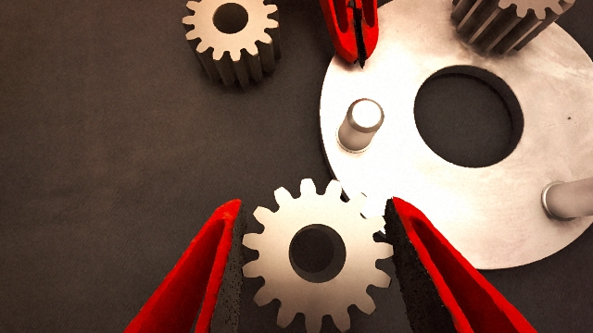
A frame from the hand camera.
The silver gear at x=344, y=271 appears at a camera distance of 88 mm.
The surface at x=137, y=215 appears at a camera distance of 149 mm.
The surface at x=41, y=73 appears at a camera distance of 164 mm.
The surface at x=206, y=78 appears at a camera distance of 164 mm.
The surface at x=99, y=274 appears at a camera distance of 143 mm.
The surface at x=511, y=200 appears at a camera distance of 142 mm.
